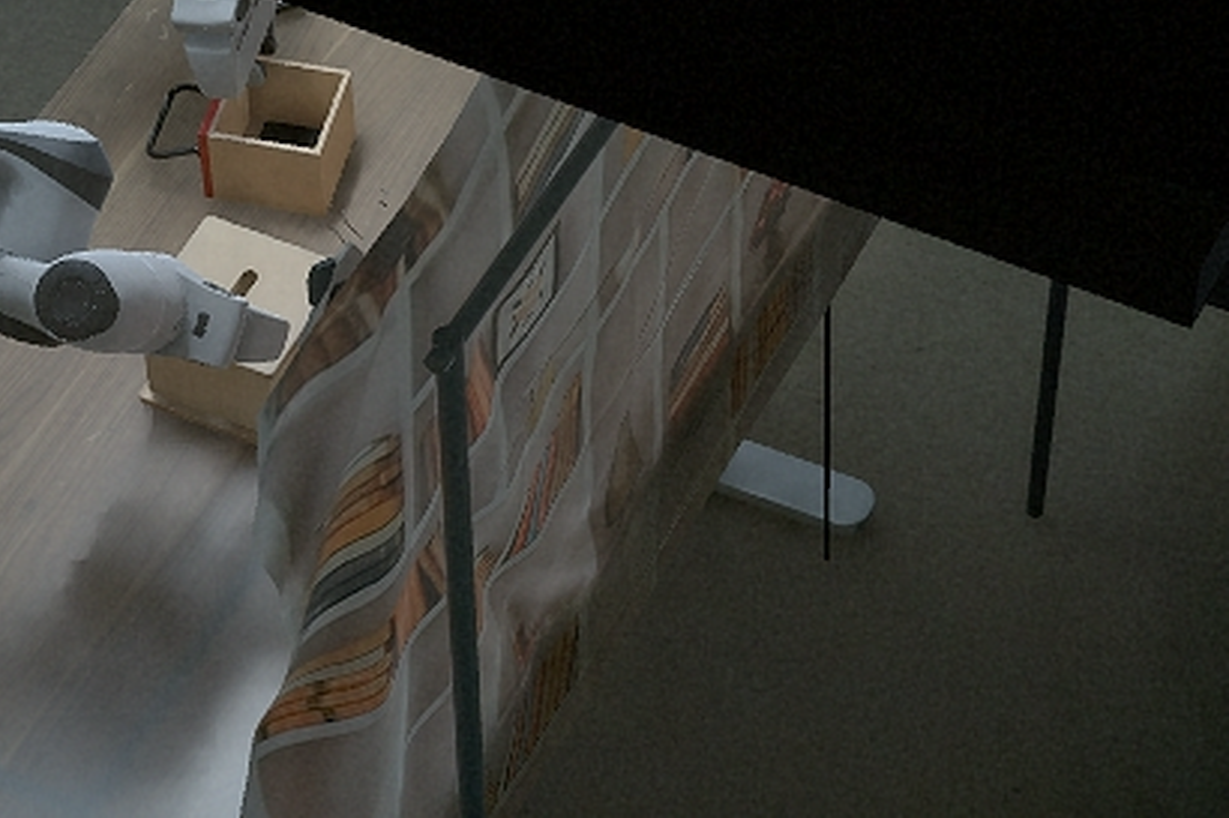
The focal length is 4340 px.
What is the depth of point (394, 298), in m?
3.037
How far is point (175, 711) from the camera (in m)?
3.818
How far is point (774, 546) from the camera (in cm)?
501.4
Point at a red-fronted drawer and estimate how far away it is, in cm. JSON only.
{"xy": [229, 142], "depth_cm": 414.9}
